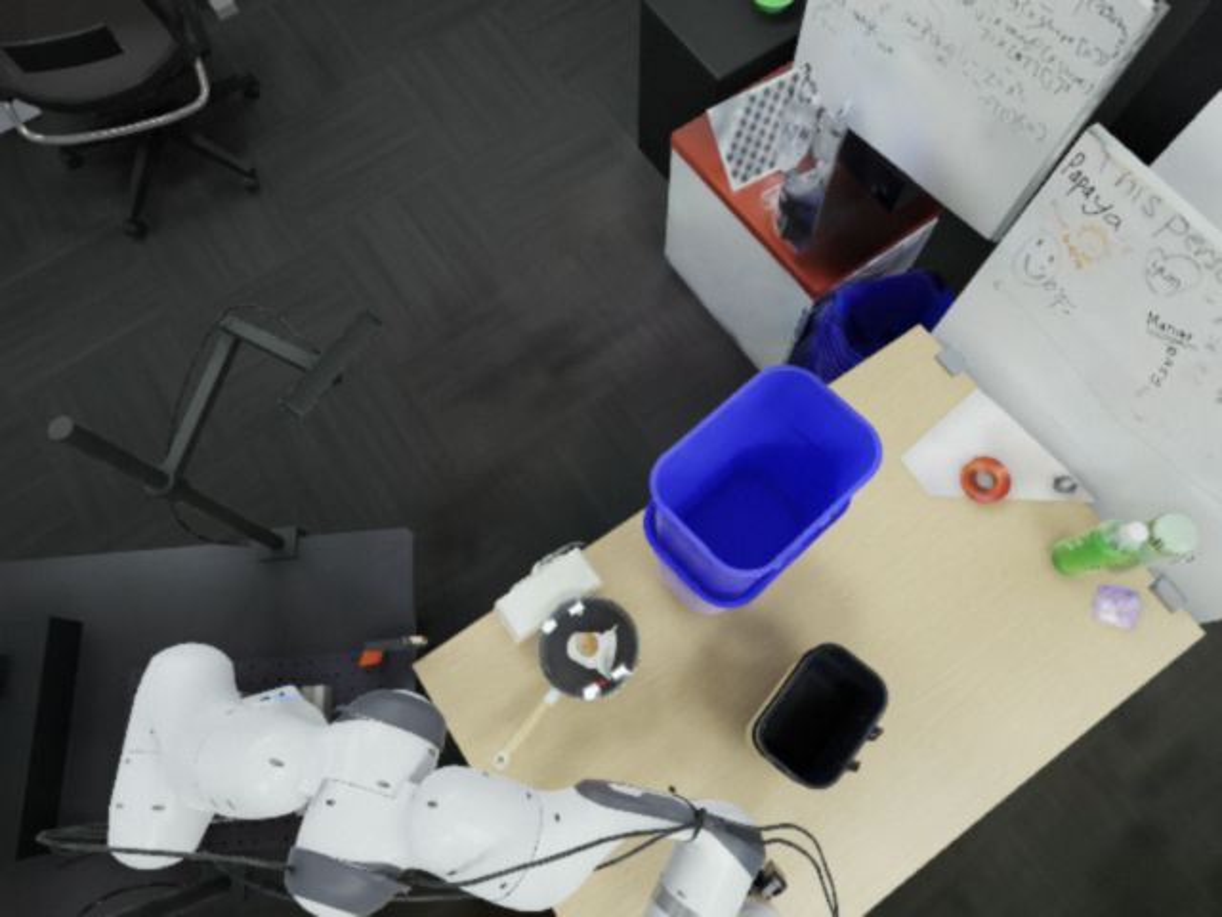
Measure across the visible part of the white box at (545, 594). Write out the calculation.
Actual size ≈ 17.6 cm
Opposite edges: (504, 623), (589, 564)
Size in the image = √((589 − 504)² + (623 − 564)²) = 103 px
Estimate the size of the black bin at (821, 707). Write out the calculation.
Actual size ≈ 19.2 cm
Opposite edges: (788, 773), (866, 665)
Size in the image = √((866 − 788)² + (773 − 665)²) = 133 px
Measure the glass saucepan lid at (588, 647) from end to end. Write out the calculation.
Actual size ≈ 16.9 cm
Opposite edges: (588, 594), (588, 701)
Size in the image = 701 − 594 = 107 px
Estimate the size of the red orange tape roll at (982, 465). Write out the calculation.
Actual size ≈ 8.3 cm
Opposite edges: (968, 462), (1002, 496)
Size in the image = √((1002 − 968)² + (496 − 462)²) = 48 px
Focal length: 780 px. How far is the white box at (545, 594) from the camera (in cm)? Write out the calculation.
Distance from the camera = focal length × actual size / size in the image = 780 × 17.6 / 103 = 133.3 cm
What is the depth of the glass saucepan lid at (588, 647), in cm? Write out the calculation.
Distance from the camera = focal length × actual size / size in the image = 780 × 16.9 / 107 = 123.2 cm
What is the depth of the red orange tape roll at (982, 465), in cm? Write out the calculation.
Distance from the camera = focal length × actual size / size in the image = 780 × 8.3 / 48 = 134.9 cm
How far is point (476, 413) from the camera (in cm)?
231.9
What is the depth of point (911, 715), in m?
1.318
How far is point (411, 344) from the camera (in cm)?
239.7
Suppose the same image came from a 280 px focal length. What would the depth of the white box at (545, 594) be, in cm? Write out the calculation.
Distance from the camera = focal length × actual size / size in the image = 280 × 17.6 / 103 = 47.8 cm
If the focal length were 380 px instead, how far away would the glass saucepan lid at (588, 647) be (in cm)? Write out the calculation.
Distance from the camera = focal length × actual size / size in the image = 380 × 16.9 / 107 = 60.0 cm
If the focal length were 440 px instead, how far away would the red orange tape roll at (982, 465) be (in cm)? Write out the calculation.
Distance from the camera = focal length × actual size / size in the image = 440 × 8.3 / 48 = 76.1 cm
